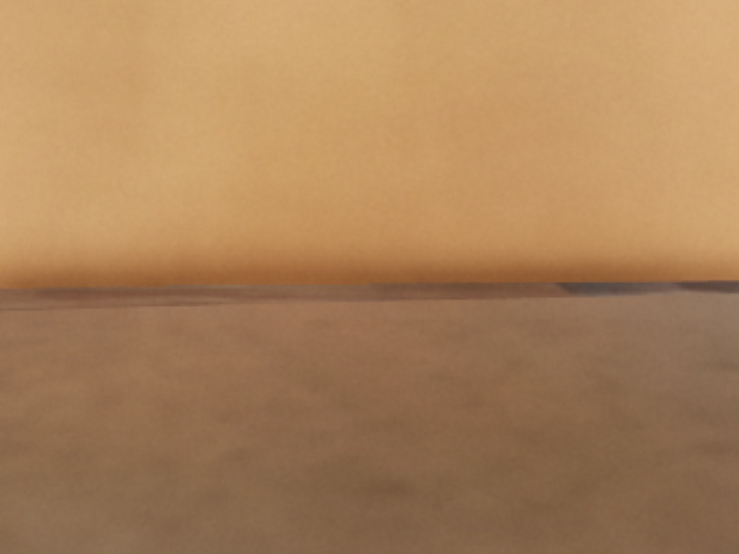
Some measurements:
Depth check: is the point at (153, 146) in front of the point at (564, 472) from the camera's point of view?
no
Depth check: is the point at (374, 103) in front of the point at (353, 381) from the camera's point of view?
no
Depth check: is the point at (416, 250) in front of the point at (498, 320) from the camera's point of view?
no
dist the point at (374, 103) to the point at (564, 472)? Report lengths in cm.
roughly 7.7 cm
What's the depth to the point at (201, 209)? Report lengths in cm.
Around 17.4 cm.
